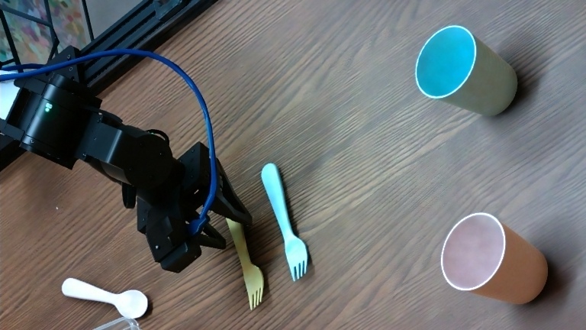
In this image, the depth of the yellow fork at (x=255, y=276) is roughly 239 cm.
The distance from the camera to the pink cup at (x=516, y=279) is 208 cm.
Of the two, point (x=26, y=221) and point (x=6, y=91), the one nearest the camera is point (x=6, y=91).
The camera sees point (x=320, y=113) at a depth of 241 cm.
